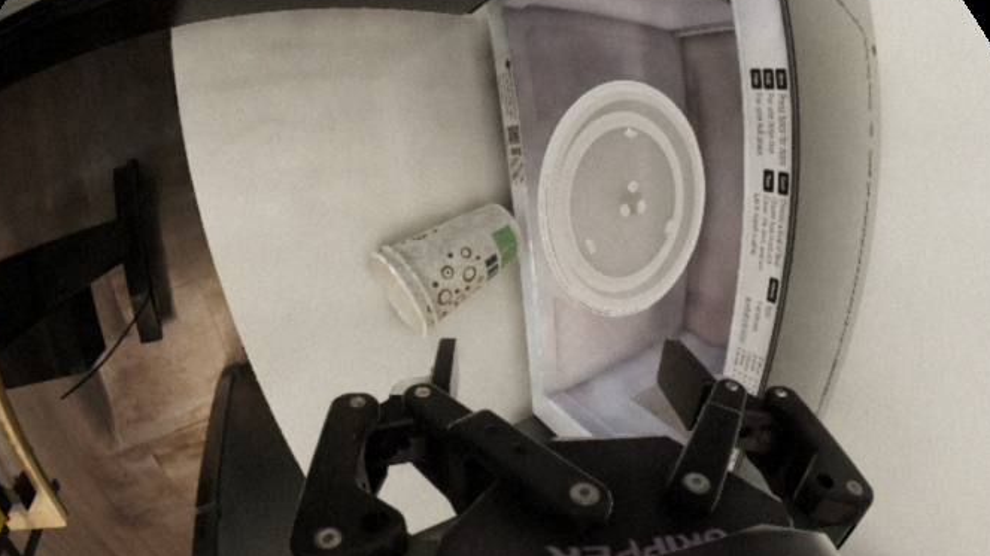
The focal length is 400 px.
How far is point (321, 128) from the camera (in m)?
0.301
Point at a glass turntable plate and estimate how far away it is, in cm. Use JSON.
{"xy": [637, 173], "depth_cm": 39.4}
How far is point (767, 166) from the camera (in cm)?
15.3
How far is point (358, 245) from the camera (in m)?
0.358
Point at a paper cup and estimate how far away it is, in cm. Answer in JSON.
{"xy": [397, 292], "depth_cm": 39.1}
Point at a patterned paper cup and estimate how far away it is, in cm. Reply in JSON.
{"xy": [442, 270], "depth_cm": 32.5}
